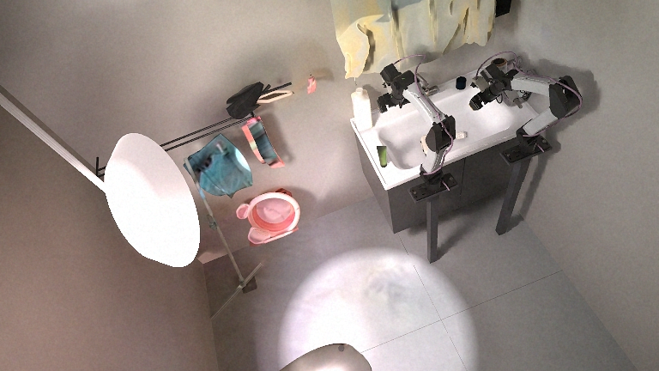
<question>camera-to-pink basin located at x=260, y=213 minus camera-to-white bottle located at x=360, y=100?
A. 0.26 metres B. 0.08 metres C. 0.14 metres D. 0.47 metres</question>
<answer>D</answer>
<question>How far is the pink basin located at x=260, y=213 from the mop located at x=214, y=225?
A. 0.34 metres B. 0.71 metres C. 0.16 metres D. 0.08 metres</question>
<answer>A</answer>
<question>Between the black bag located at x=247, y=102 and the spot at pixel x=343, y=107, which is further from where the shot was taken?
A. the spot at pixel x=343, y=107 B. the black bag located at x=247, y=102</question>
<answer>A</answer>
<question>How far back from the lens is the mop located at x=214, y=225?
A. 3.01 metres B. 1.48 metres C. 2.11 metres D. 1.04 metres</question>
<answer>C</answer>
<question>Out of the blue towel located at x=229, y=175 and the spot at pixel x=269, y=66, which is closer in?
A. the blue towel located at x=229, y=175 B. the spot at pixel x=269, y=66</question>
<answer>B</answer>
